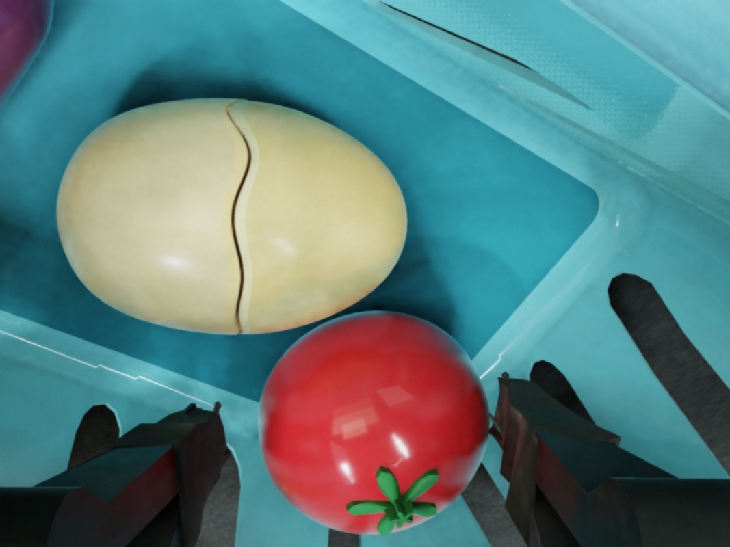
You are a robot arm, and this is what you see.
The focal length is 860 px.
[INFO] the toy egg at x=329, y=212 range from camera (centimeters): 14.4
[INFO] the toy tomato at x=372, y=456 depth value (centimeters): 17.1
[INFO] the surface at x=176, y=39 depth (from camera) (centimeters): 16.1
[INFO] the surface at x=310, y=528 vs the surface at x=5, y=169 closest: surface at x=5, y=169
